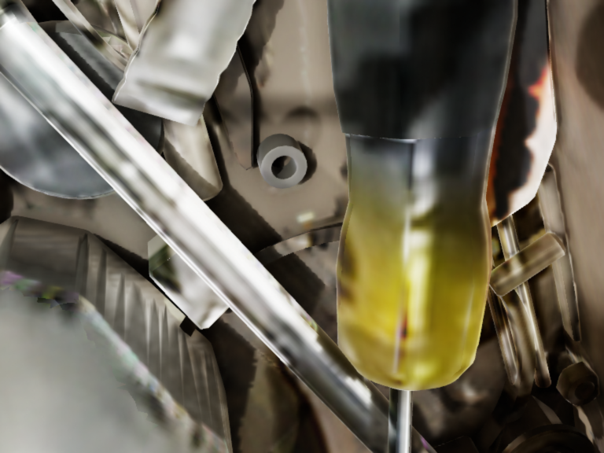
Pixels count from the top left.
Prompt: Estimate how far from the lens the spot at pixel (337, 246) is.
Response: roughly 165 mm

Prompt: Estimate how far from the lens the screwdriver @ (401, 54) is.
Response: roughly 116 mm

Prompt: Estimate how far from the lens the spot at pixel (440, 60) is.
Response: roughly 117 mm

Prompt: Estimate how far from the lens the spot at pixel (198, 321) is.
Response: roughly 153 mm

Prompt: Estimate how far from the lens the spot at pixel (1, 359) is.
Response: roughly 124 mm

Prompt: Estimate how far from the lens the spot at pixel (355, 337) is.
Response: roughly 139 mm

